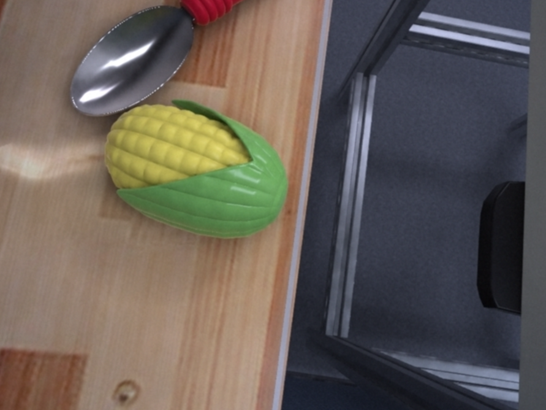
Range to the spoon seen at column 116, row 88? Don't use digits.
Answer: seven inches
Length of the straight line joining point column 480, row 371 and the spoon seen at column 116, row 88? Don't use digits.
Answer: twenty-four inches
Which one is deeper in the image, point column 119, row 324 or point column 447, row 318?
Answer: point column 447, row 318
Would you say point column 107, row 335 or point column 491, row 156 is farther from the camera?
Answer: point column 491, row 156
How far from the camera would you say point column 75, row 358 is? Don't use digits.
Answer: six inches
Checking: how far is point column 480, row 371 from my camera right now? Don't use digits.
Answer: twenty-four inches
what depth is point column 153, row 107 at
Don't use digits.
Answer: six inches
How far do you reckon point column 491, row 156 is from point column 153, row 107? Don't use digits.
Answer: forty inches
